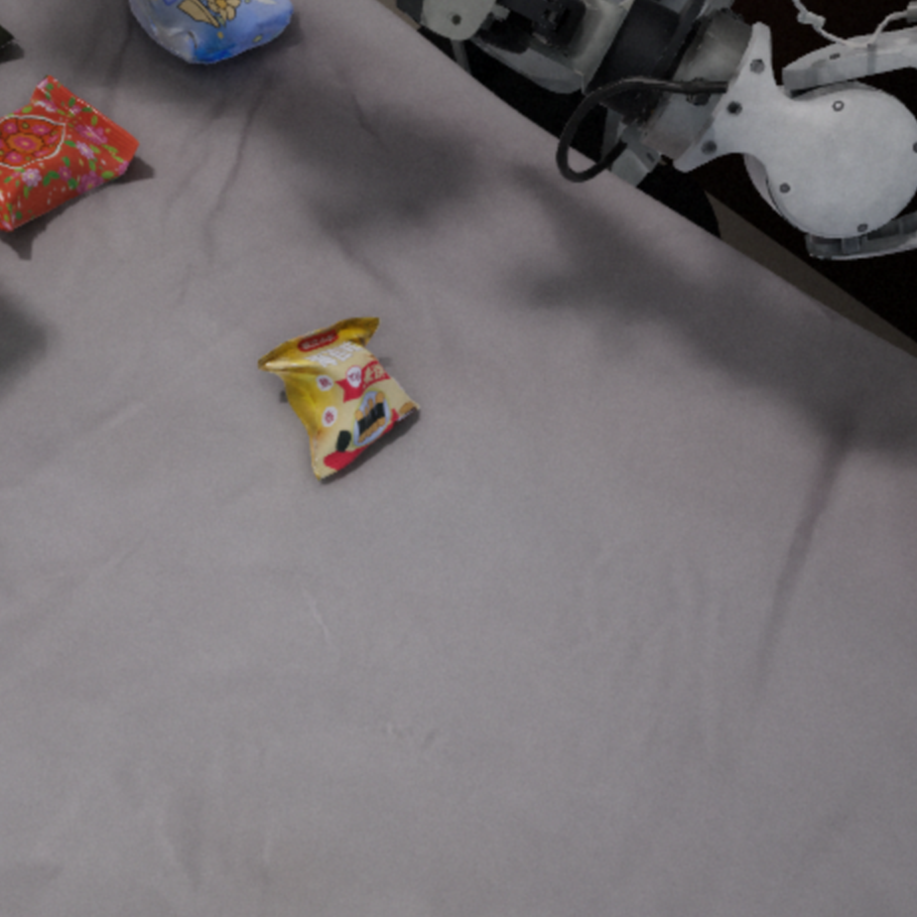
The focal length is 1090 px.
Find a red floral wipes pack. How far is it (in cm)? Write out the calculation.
Position in the image: (62, 135)
Edge pixels: (5, 115), (52, 208)
Size in pixels = sqrt((52 - 5)^2 + (208 - 115)^2) = 104 px
True size: about 6.2 cm
Depth = focal length * true size / size in pixels = 1090 * 6.2 / 104 = 65.0 cm
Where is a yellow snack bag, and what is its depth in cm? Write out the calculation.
Position in the image: (328, 372)
Edge pixels: (313, 331), (371, 442)
Size in pixels = sqrt((371 - 313)^2 + (442 - 331)^2) = 125 px
True size: about 7.4 cm
Depth = focal length * true size / size in pixels = 1090 * 7.4 / 125 = 64.5 cm
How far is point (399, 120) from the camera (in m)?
0.817
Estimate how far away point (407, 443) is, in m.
0.672
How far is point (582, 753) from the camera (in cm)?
60.0
